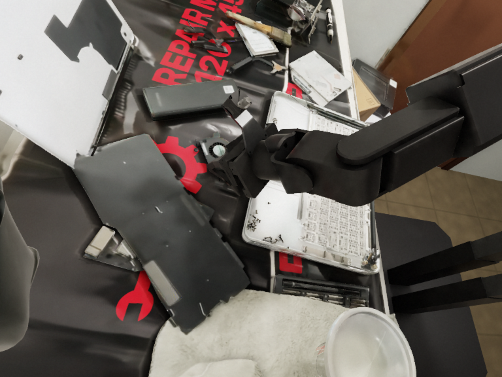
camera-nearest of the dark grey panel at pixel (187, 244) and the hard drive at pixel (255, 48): The dark grey panel
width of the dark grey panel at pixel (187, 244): 0.11 m
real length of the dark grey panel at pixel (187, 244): 0.28 m
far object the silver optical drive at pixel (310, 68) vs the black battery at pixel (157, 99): The silver optical drive
